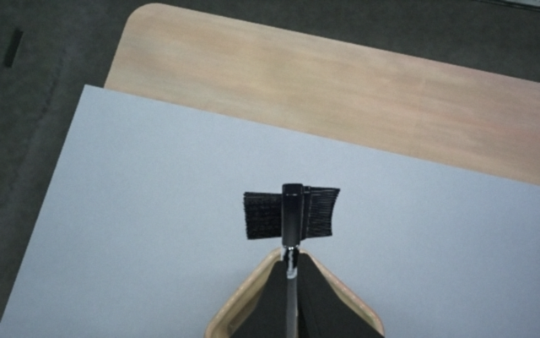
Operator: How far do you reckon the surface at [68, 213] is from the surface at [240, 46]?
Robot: The distance is about 20.6cm.
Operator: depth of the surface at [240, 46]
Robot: The camera is 46.6cm from the surface at [240, 46].
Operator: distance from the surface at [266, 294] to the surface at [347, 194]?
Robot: Best guess: 28.9cm.
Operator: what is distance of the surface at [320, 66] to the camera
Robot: Around 46.1cm.
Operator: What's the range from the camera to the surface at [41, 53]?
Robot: Approximately 119.0cm.
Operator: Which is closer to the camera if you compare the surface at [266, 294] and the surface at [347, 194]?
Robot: The surface at [266, 294] is closest.
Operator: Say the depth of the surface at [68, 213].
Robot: Maybe 40.6cm.
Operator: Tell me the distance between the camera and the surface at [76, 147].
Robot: Approximately 42.0cm.
